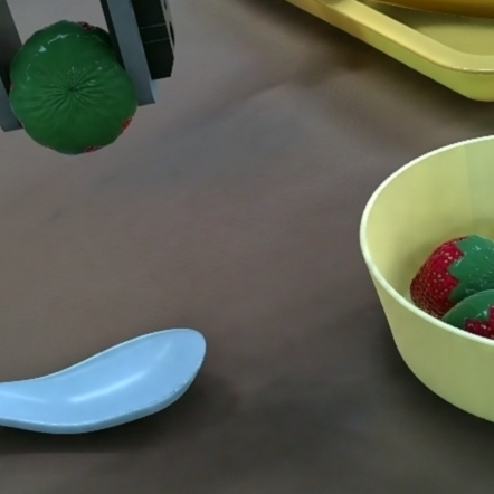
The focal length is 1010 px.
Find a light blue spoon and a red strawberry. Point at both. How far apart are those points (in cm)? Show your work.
Light blue spoon: at (100, 382), depth ≈ 35.4 cm
Red strawberry: at (84, 98), depth ≈ 24.8 cm
Difference across the image ≈ 8.6 cm
Depth difference = 35.4 - 24.8 = 10.6 cm
Total distance = √(difference across the image² + depth difference²) = √(8.6² + 10.6²) = 13.6 cm
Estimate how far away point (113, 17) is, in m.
0.243
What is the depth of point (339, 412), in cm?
33.5
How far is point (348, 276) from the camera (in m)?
0.391
